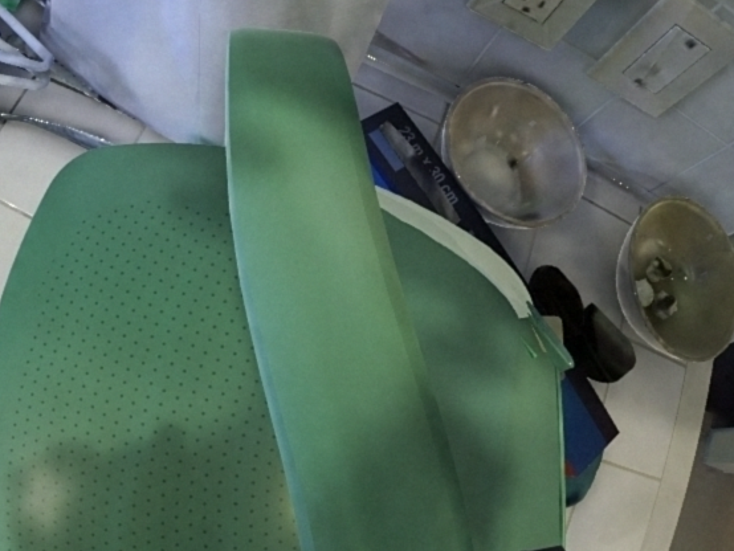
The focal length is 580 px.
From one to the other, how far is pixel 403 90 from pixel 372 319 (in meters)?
0.45

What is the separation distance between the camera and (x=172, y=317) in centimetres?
18.6

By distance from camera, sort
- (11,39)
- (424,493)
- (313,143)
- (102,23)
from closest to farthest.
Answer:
1. (424,493)
2. (313,143)
3. (102,23)
4. (11,39)

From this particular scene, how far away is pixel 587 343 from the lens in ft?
1.39

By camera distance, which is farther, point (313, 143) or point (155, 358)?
point (155, 358)

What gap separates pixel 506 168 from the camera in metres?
0.50

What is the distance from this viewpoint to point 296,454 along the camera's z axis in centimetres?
7.2

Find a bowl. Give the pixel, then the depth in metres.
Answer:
(521, 188), 0.496 metres

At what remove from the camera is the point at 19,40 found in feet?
1.34

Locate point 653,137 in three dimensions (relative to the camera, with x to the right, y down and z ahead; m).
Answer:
(0.254, -0.115, 0.462)

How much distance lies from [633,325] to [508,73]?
0.773ft

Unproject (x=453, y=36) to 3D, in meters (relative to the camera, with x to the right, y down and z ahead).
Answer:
(0.074, -0.191, 0.443)

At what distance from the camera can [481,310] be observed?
0.666 ft

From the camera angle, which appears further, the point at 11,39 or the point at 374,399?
the point at 11,39

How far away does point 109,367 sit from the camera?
179 mm

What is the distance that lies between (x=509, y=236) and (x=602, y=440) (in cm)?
18.7

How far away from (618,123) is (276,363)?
47.4 centimetres

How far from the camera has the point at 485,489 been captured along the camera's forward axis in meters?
0.18
